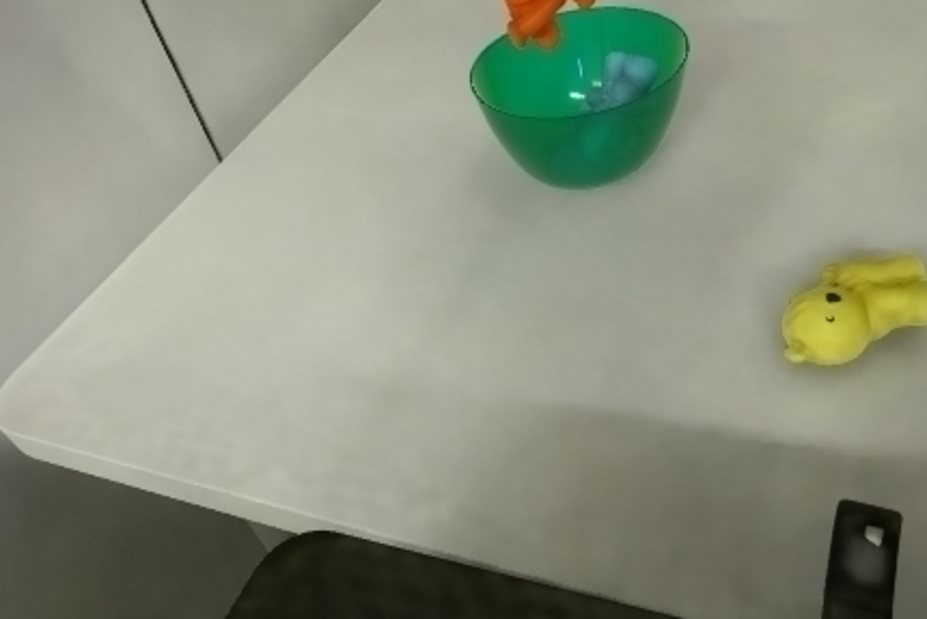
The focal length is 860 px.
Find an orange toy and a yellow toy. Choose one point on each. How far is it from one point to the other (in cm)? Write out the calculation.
Orange toy: at (533, 11), depth ≈ 55.1 cm
Yellow toy: at (828, 318), depth ≈ 46.0 cm
Difference across the image ≈ 25.7 cm
Depth difference = 55.1 - 46.0 = 9.1 cm
Distance = sqrt(difference across the image^2 + depth difference^2) = sqrt(25.7^2 + 9.1^2) = 27.3 cm
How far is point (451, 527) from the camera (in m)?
0.459
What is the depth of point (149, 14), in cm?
67.2
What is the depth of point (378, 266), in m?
0.620
